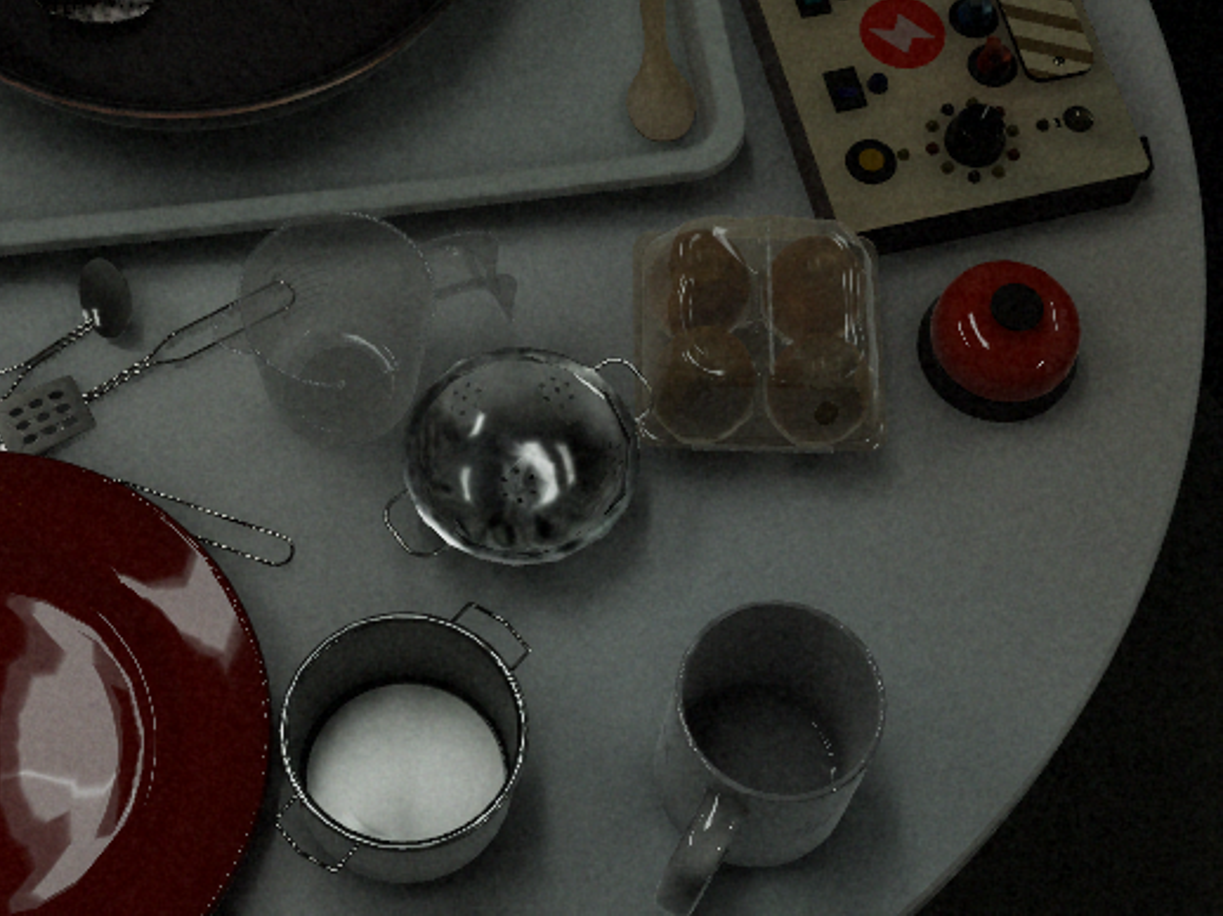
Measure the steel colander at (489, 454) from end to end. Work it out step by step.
Real size ≈ 10.1 cm
Edges: (401, 443), (639, 473)
Size in pixels = √((639 − 401)² + (473 − 443)²) = 240 px
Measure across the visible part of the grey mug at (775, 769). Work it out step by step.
Real size ≈ 8.1 cm
Edges: (659, 737), (854, 792)
Size in pixels = √((854 − 659)² + (792 − 737)²) = 203 px
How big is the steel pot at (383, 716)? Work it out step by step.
Real size ≈ 10.9 cm
Edges: (396, 882), (409, 612)
Size in pixels = √((409 − 396)² + (882 − 612)²) = 270 px
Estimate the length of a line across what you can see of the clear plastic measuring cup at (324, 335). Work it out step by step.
Real size ≈ 9.6 cm
Edges: (264, 388), (435, 238)
Size in pixels = √((435 − 264)² + (388 − 238)²) = 227 px
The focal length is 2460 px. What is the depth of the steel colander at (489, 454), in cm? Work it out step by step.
Depth = focal length × real size ÷ size in pixels = 2460 × 10.1 ÷ 240 = 103.5 cm
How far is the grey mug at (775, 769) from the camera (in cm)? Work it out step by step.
Depth = focal length × real size ÷ size in pixels = 2460 × 8.1 ÷ 203 = 98.2 cm
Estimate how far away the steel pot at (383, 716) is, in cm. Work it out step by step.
Depth = focal length × real size ÷ size in pixels = 2460 × 10.9 ÷ 270 = 99.3 cm
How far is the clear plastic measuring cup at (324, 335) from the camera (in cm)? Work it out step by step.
Depth = focal length × real size ÷ size in pixels = 2460 × 9.6 ÷ 227 = 104.0 cm
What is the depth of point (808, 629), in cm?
96.6
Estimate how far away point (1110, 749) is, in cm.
179.3
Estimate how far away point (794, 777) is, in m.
1.015
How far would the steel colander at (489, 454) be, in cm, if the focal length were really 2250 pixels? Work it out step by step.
Depth = focal length × real size ÷ size in pixels = 2250 × 10.1 ÷ 240 = 94.7 cm
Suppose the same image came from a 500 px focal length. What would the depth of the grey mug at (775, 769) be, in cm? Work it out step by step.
Depth = focal length × real size ÷ size in pixels = 500 × 8.1 ÷ 203 = 20.0 cm
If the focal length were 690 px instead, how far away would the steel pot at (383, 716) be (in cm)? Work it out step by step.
Depth = focal length × real size ÷ size in pixels = 690 × 10.9 ÷ 270 = 27.9 cm
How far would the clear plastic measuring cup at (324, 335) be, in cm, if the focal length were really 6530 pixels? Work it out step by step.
Depth = focal length × real size ÷ size in pixels = 6530 × 9.6 ÷ 227 = 276.2 cm
